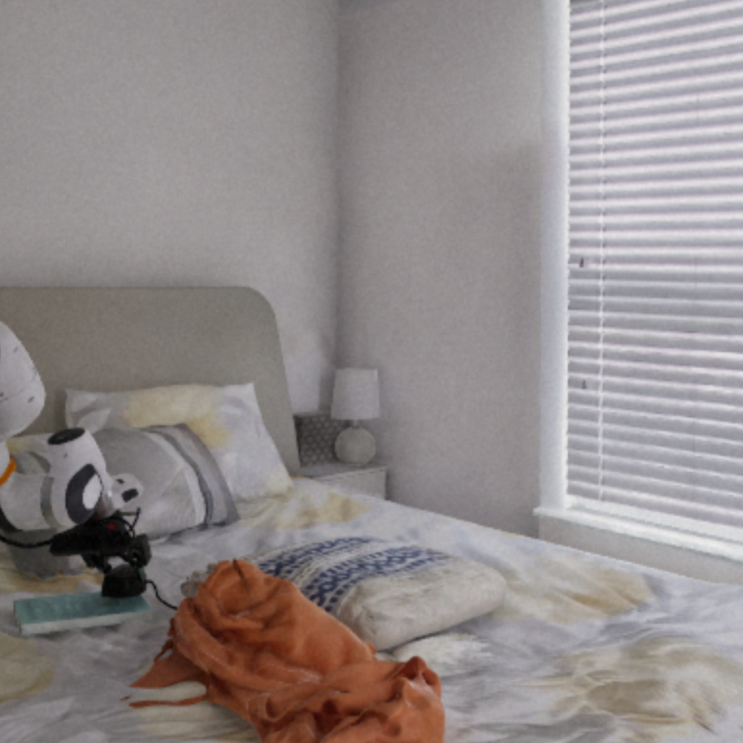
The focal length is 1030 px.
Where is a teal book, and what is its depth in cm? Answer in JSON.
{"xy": [58, 613], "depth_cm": 192.0}
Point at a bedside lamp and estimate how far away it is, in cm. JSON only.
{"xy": [351, 449], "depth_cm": 349.6}
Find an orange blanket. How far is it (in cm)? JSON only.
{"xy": [333, 693], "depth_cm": 142.2}
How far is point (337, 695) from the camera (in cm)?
142.2
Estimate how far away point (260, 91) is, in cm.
348.5
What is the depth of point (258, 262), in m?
3.503
